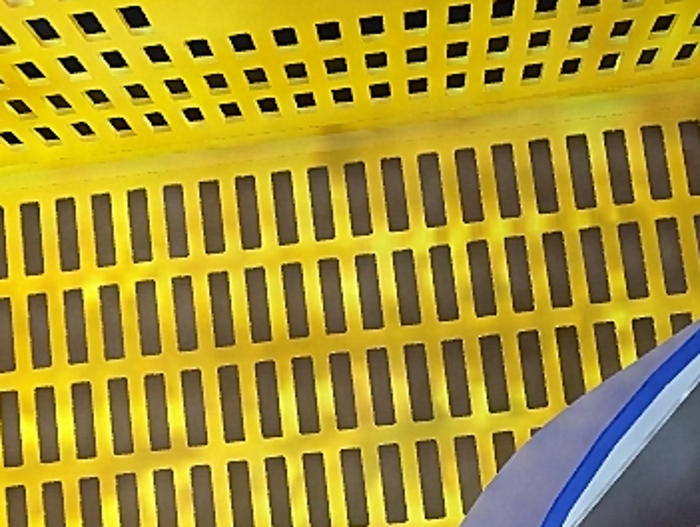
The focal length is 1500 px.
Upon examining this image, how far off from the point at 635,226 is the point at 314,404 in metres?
0.118

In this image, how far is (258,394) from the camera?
48.1cm

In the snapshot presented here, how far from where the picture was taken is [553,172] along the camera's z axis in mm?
487

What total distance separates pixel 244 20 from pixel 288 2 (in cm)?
1.5

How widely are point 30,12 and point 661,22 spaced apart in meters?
0.205

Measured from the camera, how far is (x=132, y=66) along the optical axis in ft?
1.415

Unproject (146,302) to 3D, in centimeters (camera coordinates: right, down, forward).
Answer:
(-6.6, 1.3, 48.8)

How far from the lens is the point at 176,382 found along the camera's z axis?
1.578 feet

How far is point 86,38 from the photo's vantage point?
414mm

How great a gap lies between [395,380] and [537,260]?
5.9 cm

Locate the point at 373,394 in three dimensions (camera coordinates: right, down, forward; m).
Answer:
(0.008, 0.042, 0.479)

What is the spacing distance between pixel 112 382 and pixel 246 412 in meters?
0.045

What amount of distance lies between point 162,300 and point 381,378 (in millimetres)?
76

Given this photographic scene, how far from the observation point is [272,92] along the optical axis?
0.458 meters

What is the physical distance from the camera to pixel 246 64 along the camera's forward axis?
0.438 metres

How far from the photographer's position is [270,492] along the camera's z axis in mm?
476

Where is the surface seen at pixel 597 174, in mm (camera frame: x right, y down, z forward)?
(80, -29, 483)

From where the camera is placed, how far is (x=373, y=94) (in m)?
0.495
